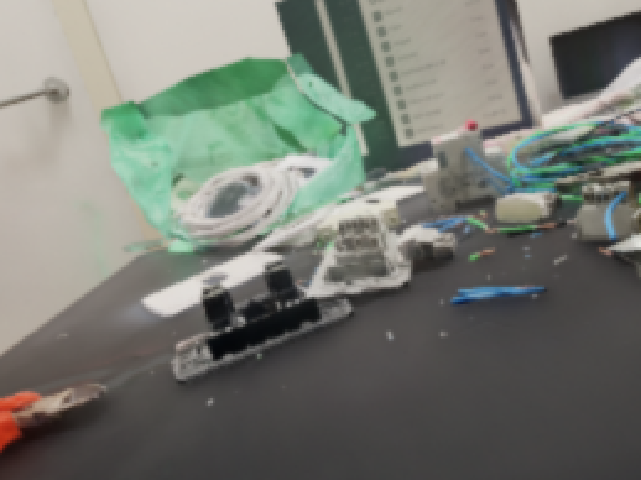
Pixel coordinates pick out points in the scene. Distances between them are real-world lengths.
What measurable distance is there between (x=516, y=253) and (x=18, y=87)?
1.138m

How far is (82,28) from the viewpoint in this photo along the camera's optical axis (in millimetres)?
1149

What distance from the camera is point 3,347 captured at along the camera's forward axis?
1391 millimetres

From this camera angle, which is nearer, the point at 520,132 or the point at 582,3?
the point at 520,132

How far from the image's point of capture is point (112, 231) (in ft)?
4.192

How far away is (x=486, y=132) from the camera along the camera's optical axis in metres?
0.724

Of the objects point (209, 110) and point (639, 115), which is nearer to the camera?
point (639, 115)

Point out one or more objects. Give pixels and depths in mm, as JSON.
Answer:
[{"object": "white cable coil", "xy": [204, 201], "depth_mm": 766}]

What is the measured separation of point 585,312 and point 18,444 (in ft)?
1.036

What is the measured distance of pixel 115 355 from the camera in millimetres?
450

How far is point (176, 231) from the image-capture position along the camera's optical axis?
692 millimetres

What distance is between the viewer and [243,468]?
0.256 metres

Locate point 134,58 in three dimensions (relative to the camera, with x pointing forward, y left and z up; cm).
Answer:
(116.8, 35.1, 35.2)

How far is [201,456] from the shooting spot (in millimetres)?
276

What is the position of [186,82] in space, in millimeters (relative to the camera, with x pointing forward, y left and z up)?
(741, 161, 195)

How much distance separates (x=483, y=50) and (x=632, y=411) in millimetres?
571

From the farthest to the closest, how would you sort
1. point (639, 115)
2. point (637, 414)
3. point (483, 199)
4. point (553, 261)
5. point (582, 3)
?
1. point (582, 3)
2. point (639, 115)
3. point (483, 199)
4. point (553, 261)
5. point (637, 414)

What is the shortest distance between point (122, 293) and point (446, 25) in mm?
479
